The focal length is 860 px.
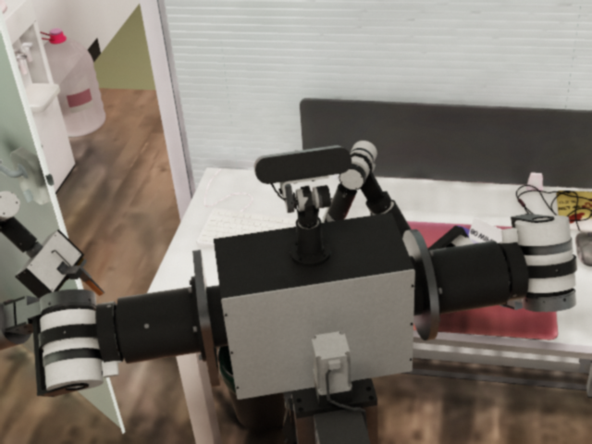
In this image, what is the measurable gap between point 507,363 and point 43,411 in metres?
1.539

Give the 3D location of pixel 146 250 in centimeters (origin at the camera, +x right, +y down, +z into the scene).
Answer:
(-60.0, 11.3, 346.9)

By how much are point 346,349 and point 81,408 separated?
1.707 meters

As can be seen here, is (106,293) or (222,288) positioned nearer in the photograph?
(222,288)

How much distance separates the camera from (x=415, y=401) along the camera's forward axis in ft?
9.103

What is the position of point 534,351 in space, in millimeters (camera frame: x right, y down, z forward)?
(553, 299, 2004)

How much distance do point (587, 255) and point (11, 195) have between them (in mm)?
1348

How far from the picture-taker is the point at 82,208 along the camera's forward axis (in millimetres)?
3721

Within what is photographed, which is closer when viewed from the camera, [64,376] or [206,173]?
[64,376]

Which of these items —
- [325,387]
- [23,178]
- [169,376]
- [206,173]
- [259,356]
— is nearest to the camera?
[325,387]

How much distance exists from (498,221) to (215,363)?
1.067m

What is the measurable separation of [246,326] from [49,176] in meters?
0.881

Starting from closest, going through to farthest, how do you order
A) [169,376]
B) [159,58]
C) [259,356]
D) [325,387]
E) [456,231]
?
[325,387], [259,356], [456,231], [159,58], [169,376]

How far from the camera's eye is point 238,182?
250.0cm

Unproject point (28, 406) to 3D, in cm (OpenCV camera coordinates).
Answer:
(-88.8, 61.2, 286.4)

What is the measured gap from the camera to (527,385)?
110.13 inches

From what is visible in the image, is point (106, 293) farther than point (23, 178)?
Yes

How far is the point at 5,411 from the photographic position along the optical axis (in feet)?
9.366

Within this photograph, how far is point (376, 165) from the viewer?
7.983ft

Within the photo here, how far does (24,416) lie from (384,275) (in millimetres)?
1815

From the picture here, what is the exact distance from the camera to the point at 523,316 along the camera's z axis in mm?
2000

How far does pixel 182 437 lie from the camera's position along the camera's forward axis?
272.1 cm

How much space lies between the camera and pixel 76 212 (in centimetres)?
370.2
